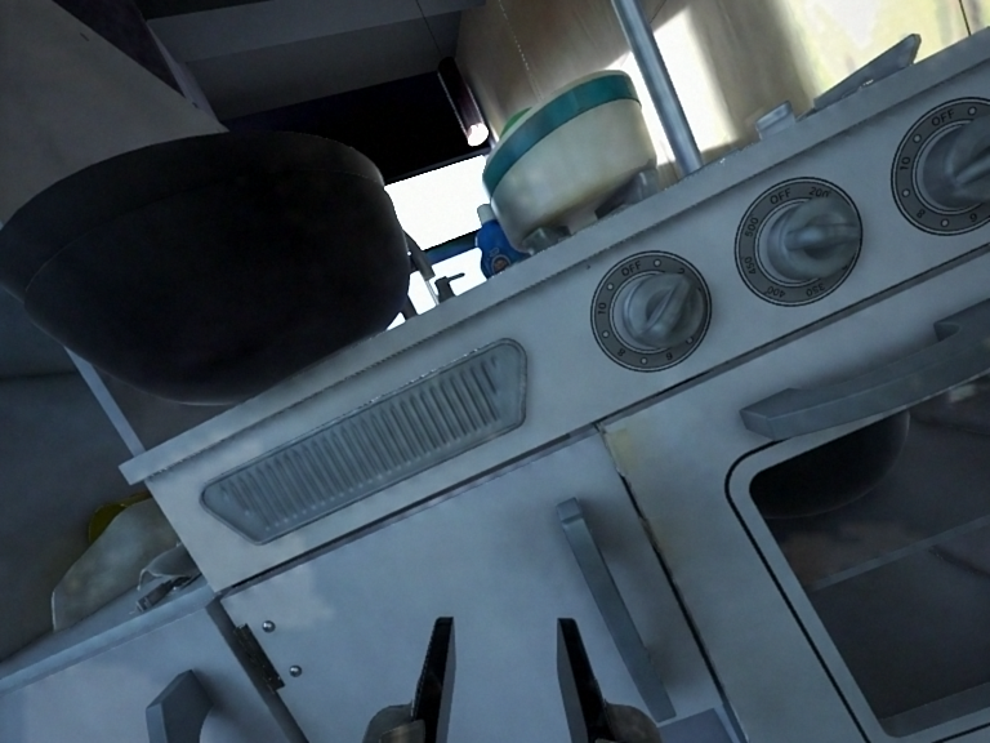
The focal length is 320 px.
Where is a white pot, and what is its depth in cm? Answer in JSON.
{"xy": [549, 177], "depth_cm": 19.8}
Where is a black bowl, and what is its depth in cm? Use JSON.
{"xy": [41, 214], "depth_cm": 9.8}
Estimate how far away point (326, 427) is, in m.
0.167
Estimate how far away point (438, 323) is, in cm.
15.6
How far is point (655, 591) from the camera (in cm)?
17.6
